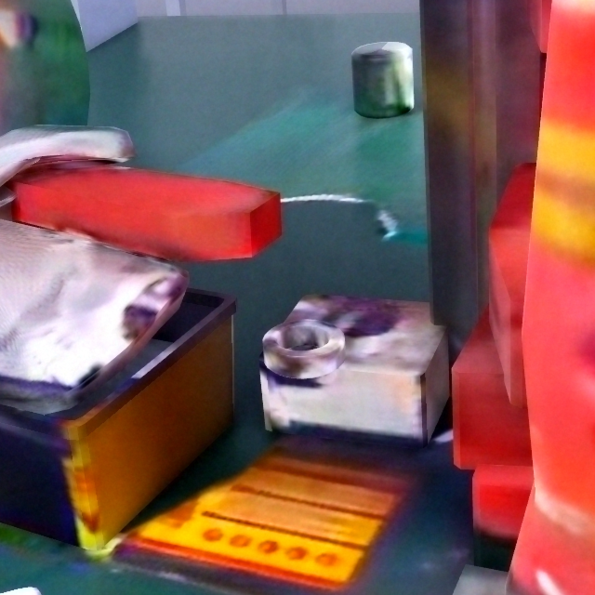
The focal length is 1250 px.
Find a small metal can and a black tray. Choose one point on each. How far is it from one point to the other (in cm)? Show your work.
Small metal can: pixel (376, 100), depth: about 109.6 cm
Black tray: pixel (77, 498), depth: about 56.1 cm
Offset in the image plane: about 34.9 cm
Depth offset = 109.6 - 56.1 = 53.5 cm
Total distance = sqrt(offset in the image plane^2 + depth offset^2) = sqrt(34.9^2 + 53.5^2) = 63.9 cm
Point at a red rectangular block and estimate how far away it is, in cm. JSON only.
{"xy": [118, 195], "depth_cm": 63.0}
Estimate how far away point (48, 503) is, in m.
0.575
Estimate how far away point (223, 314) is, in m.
0.626
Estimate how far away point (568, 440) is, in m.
0.389
